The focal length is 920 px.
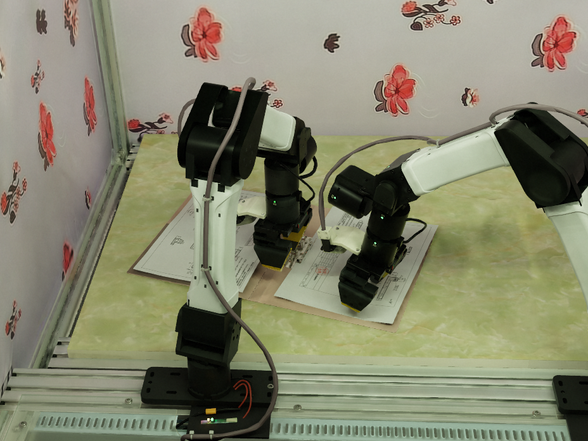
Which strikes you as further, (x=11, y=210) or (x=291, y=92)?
(x=291, y=92)

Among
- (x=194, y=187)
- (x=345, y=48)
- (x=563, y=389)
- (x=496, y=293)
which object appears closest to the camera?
(x=194, y=187)

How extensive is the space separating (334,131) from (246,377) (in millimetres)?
780

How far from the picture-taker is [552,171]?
3.882 feet

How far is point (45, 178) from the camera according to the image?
1.591 m

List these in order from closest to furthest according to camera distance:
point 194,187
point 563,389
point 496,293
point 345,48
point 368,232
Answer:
point 194,187 < point 563,389 < point 368,232 < point 496,293 < point 345,48

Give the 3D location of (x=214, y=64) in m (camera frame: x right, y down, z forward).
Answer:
(-0.168, -0.330, 1.938)

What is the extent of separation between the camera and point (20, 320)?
1.474 m

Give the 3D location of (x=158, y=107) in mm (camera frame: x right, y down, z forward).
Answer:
(-296, -247, 2001)

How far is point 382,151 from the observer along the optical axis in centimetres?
195.9

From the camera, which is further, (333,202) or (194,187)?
(333,202)

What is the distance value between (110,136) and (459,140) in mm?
973

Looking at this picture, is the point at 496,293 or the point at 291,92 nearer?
the point at 496,293

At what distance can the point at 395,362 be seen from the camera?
1447 mm

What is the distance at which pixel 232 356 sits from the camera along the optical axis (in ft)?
4.340

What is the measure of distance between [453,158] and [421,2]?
25.74 inches

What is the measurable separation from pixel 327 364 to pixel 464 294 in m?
0.280

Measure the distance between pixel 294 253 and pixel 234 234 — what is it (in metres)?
0.394

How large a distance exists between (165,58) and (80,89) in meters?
0.222

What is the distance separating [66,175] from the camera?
1712 mm

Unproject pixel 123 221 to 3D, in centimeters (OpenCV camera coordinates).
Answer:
(-32.8, 0.2, 175.9)

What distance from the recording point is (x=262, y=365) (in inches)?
57.27

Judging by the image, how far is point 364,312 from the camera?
1.527 metres
